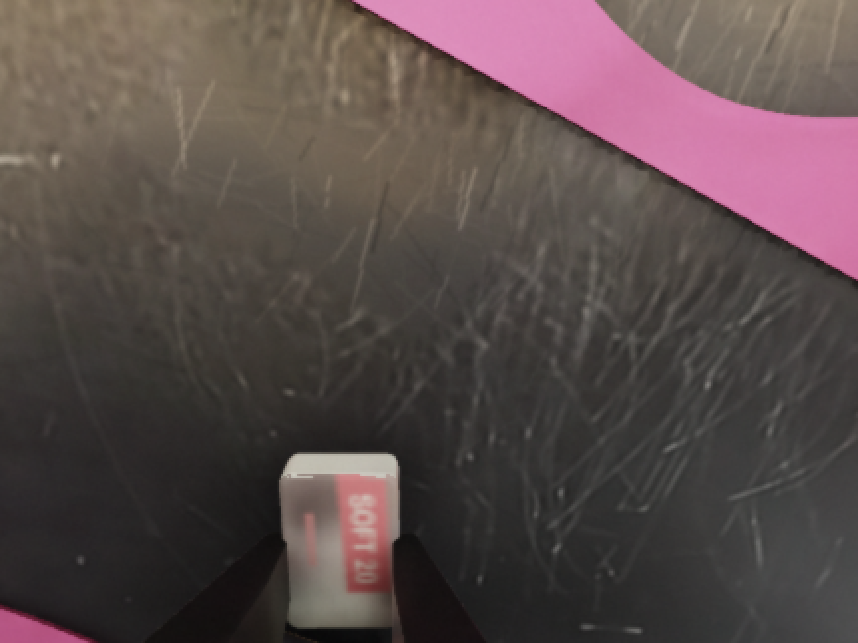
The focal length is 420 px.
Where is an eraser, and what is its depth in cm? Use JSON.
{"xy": [353, 562], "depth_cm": 7.3}
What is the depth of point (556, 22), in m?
0.073
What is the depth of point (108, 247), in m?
0.084
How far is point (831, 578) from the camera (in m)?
0.101
